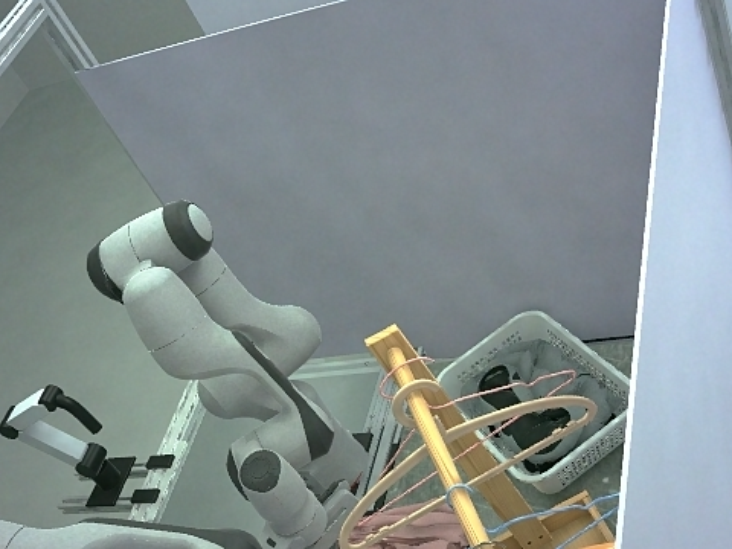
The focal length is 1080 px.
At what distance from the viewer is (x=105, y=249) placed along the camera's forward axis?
1761mm

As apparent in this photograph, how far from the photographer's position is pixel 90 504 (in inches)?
95.01

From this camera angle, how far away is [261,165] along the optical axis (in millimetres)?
2063

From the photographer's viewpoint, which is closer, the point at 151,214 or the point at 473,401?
the point at 151,214

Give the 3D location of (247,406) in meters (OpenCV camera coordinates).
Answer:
(-0.212, 0.237, 1.947)

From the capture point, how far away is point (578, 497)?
1835 mm

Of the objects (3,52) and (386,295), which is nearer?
(3,52)

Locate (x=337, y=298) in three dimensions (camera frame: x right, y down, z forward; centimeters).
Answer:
(-6.0, 5.0, 229.1)

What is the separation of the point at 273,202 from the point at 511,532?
30.86 inches

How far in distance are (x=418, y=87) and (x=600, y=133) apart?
316mm

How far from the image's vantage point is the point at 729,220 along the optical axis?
163.6cm

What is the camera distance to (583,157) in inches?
73.02

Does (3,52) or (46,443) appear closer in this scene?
(3,52)

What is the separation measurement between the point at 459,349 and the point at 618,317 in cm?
37.3

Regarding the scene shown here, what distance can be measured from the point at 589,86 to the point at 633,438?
0.95 m

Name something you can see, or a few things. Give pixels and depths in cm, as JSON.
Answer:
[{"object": "cream hanger", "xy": [580, 400], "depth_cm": 153.2}]

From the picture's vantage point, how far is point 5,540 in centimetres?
136.1

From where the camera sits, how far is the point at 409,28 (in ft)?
5.77
